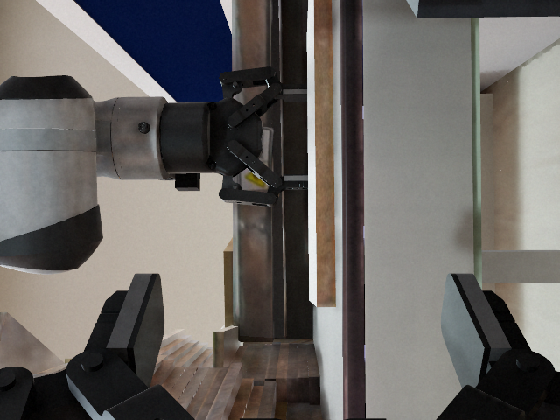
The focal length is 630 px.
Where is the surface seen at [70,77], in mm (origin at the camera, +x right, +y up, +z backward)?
(-196, 124, -594)

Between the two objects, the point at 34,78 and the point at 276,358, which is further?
the point at 276,358

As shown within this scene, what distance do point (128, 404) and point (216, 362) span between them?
633 millimetres

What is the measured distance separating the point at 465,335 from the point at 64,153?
1.521 ft

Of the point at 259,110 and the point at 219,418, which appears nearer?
the point at 219,418

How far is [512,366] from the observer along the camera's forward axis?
146 millimetres

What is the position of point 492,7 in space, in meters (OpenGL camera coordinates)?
(0.048, 0.046, -0.144)

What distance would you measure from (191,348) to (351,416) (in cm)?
56.4

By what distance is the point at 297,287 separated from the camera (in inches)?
39.32

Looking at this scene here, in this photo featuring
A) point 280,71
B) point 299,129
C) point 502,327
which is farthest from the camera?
point 299,129

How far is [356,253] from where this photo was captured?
1.169ft

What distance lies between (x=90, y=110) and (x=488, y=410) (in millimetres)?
525

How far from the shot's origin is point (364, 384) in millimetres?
356

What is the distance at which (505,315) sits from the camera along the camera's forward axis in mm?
172

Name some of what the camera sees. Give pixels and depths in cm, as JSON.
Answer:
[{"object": "particleboard panel", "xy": [173, 357], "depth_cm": 77.5}]

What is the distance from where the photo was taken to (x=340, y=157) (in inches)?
14.33

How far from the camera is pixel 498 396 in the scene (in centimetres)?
13.7

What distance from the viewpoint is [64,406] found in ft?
0.465
